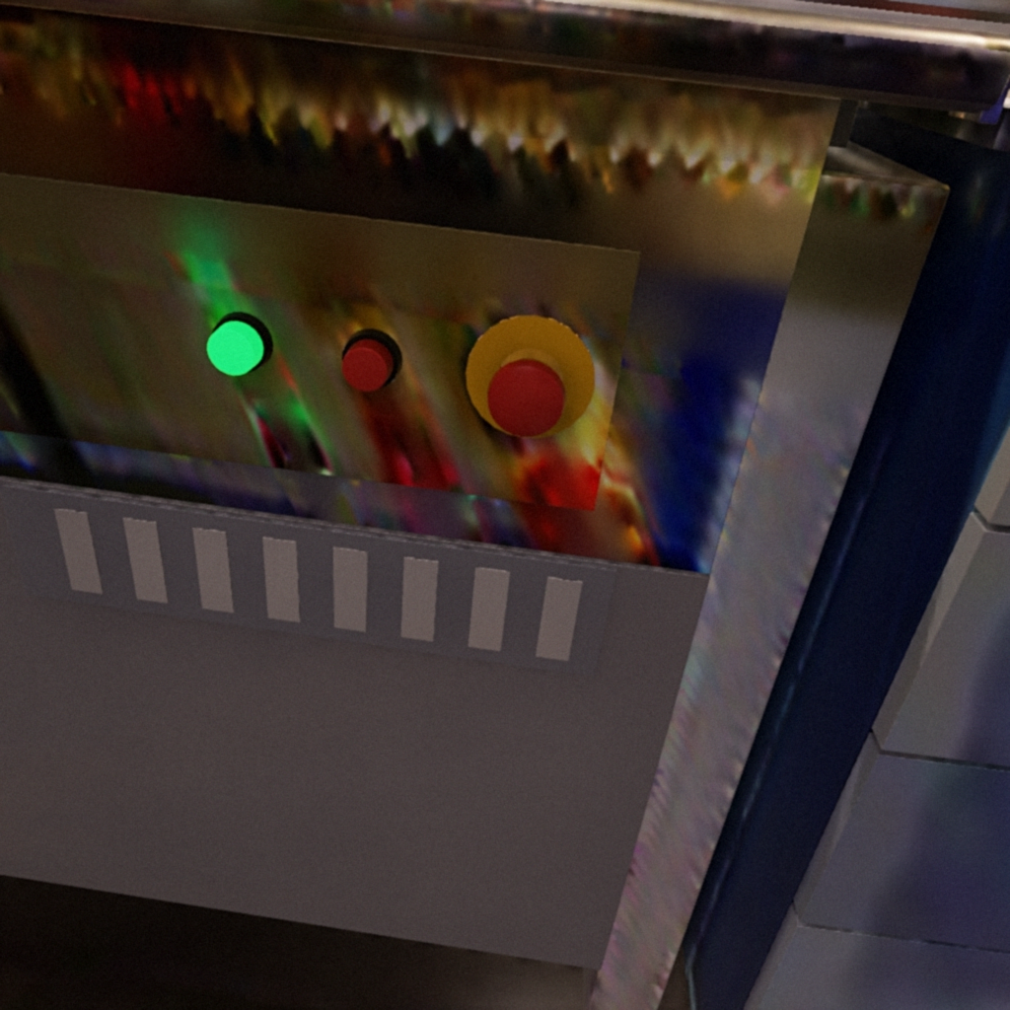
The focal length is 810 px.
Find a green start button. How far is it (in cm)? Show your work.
Position in the image: (239, 351)
Edge pixels: (215, 365), (255, 331)
Size in the image = √((255 − 215)² + (365 − 331)²) = 52 px
Actual size ≈ 2.9 cm
Depth = focal length × actual size / size in the image = 810 × 2.9 / 52 = 45.2 cm
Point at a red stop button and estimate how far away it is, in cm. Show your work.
Position in the image: (366, 374)
Edge pixels: (356, 388), (378, 343)
Size in the image = √((378 − 356)² + (388 − 343)²) = 50 px
Actual size ≈ 2.7 cm
Depth = focal length × actual size / size in the image = 810 × 2.7 / 50 = 43.7 cm
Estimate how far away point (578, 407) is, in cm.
45.6
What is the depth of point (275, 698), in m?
0.598
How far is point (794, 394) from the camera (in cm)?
44.4
